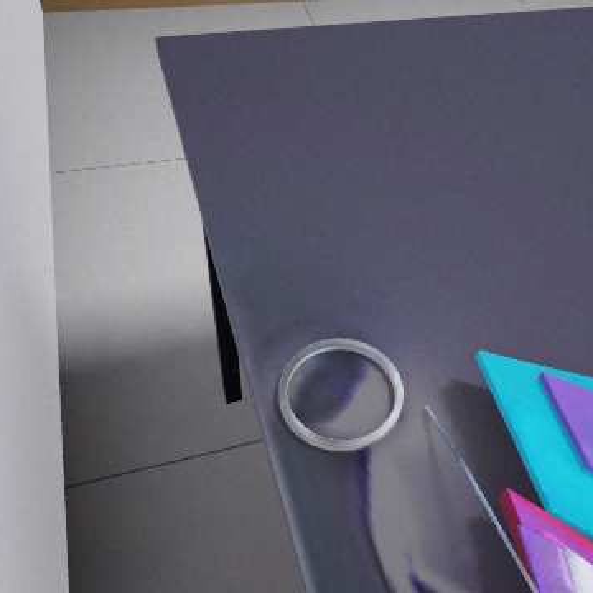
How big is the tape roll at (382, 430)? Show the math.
Physical size: about 8.6 cm
Opposite edges: (278, 395), (403, 395)
Size in pixels = 403 - 278 = 125 px
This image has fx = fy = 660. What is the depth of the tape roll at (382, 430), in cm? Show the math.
Depth = focal length * physical size / size in pixels = 660 * 8.6 / 125 = 45.4 cm
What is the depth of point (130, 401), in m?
1.21
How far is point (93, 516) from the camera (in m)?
1.07
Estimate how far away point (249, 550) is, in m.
1.07
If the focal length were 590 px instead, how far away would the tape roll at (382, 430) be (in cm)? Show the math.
Depth = focal length * physical size / size in pixels = 590 * 8.6 / 125 = 40.6 cm
